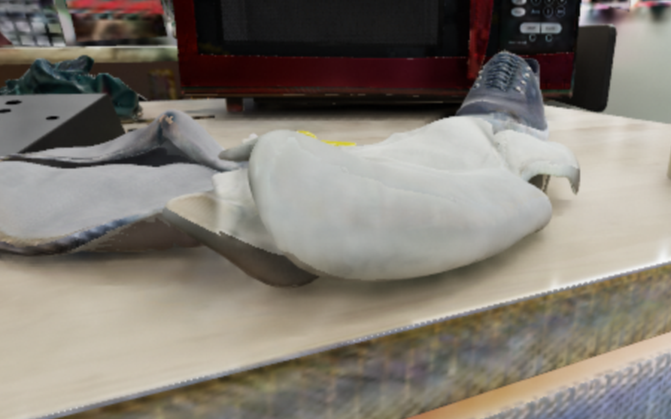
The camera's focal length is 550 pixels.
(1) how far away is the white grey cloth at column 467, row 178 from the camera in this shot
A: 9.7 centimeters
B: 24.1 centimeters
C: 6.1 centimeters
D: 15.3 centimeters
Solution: B
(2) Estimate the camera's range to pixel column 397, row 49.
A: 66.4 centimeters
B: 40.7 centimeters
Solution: A
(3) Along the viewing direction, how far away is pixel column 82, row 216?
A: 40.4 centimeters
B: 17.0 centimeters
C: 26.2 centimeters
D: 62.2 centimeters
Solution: C
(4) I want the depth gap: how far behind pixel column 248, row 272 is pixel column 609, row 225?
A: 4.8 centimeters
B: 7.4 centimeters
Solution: B
